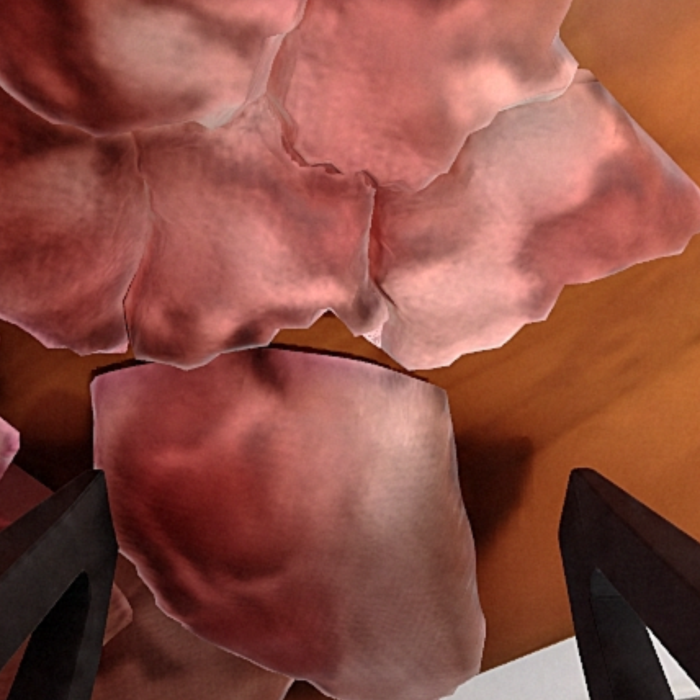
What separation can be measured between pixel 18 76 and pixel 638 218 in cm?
7.0

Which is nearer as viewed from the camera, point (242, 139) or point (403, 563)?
point (242, 139)

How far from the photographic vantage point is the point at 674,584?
8.1 cm

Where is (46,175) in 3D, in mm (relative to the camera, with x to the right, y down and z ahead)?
(-35, -20, 89)

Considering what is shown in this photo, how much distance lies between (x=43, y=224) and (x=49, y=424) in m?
0.04

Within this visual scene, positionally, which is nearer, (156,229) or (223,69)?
(223,69)

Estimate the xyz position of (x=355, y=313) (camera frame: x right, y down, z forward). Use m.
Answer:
(0.001, -0.005, 0.101)

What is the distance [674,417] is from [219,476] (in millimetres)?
72

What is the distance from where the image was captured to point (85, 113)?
78 millimetres

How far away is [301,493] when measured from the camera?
10.9 centimetres

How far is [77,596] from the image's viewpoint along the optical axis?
0.10 metres

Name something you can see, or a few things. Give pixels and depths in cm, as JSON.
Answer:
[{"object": "raw meat slice", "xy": [228, 453], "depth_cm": 10.6}]

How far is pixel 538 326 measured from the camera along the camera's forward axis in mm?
115

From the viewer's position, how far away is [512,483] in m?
0.13

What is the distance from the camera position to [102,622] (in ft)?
0.36

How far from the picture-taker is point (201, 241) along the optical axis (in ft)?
0.31

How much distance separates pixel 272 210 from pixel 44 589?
2.03 inches

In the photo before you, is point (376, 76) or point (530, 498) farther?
point (530, 498)
